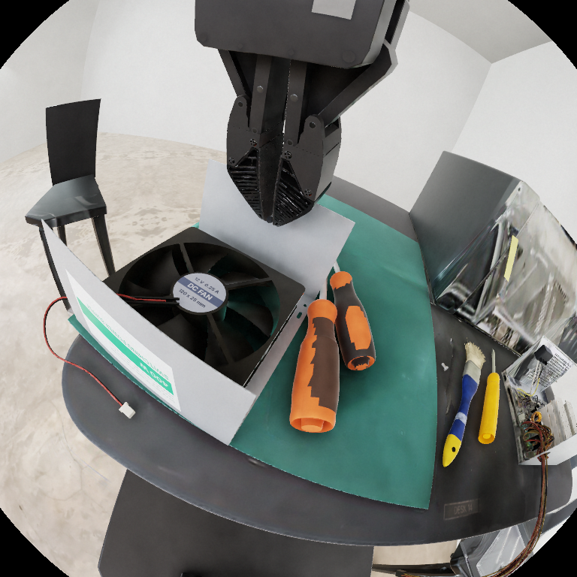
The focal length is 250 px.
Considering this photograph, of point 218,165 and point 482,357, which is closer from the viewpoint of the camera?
point 218,165

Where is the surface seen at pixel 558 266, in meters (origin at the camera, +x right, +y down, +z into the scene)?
(0.372, -0.031, 0.197)

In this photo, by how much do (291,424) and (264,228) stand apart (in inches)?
6.19

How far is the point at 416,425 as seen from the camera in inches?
6.43

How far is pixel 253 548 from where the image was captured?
0.30m

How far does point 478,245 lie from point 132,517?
0.74 m

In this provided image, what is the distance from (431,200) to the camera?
465mm

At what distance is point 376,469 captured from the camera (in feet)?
0.43

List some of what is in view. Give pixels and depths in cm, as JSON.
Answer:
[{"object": "grey metal cover", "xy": [140, 337], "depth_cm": 8.1}, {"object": "yellow handled screwdriver", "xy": [493, 400], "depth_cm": 18.6}, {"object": "blue handled brush", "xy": [456, 436], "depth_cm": 15.6}, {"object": "black chair", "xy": [72, 151], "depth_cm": 68.6}, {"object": "orange brown handled screwdriver", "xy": [306, 417], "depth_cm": 12.5}]

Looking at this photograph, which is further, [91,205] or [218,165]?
[91,205]

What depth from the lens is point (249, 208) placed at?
208 mm

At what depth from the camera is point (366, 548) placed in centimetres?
33.0

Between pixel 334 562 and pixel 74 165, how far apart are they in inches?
63.97

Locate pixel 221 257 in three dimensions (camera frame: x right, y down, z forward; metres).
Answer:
(-0.056, -0.026, 0.202)

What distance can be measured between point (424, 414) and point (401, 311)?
12.5cm

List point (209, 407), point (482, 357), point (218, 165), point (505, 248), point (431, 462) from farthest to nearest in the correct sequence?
point (482, 357) > point (505, 248) > point (218, 165) > point (431, 462) > point (209, 407)

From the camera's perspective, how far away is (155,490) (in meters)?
0.33

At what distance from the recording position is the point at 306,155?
0.11 metres
